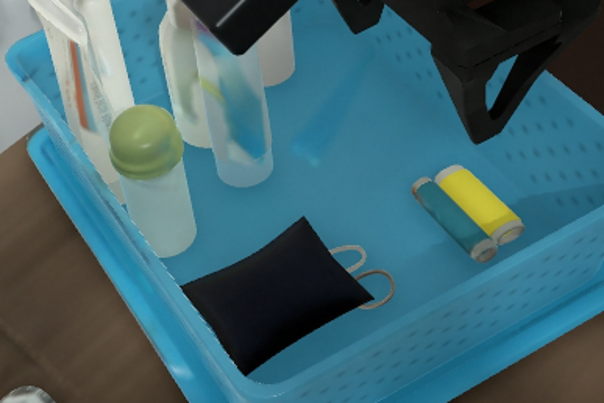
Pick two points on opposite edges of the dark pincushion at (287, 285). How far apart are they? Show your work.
Physical size ≈ 7.3 cm
Edge pixels: (214, 330), (333, 258)
Size in the image = √((333 − 214)² + (330 − 258)²) = 139 px
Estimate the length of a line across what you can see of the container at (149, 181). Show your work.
Physical size ≈ 3.4 cm
Edge pixels: (122, 187), (185, 174)
Size in the image = √((185 − 122)² + (187 − 174)²) = 64 px
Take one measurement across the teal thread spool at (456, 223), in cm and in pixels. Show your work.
Physical size ≈ 6.1 cm
Edge pixels: (415, 182), (492, 259)
Size in the image = √((492 − 415)² + (259 − 182)²) = 109 px
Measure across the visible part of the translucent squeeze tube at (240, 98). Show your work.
Physical size ≈ 3.4 cm
Edge pixels: (204, 104), (265, 94)
Size in the image = √((265 − 204)² + (104 − 94)²) = 62 px
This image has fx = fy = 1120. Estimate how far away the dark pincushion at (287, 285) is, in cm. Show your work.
Distance = focal length × physical size ÷ size in the image = 1120 × 7.3 ÷ 139 = 58.8 cm
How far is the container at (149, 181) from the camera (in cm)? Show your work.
Distance = focal length × physical size ÷ size in the image = 1120 × 3.4 ÷ 64 = 59.5 cm
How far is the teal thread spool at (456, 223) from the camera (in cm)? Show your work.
Distance = focal length × physical size ÷ size in the image = 1120 × 6.1 ÷ 109 = 62.7 cm
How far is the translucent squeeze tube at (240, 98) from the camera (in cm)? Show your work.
Distance = focal length × physical size ÷ size in the image = 1120 × 3.4 ÷ 62 = 61.4 cm
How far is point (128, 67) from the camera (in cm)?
69.6
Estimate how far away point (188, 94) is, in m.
0.645
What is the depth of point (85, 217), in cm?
64.6
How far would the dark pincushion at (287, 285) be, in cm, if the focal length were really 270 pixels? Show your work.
Distance = focal length × physical size ÷ size in the image = 270 × 7.3 ÷ 139 = 14.2 cm
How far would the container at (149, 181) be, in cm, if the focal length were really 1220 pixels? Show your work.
Distance = focal length × physical size ÷ size in the image = 1220 × 3.4 ÷ 64 = 64.8 cm
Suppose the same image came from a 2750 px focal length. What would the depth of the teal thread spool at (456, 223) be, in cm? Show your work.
Distance = focal length × physical size ÷ size in the image = 2750 × 6.1 ÷ 109 = 153.9 cm
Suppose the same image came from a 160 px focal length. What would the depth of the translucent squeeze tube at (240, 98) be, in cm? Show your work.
Distance = focal length × physical size ÷ size in the image = 160 × 3.4 ÷ 62 = 8.8 cm
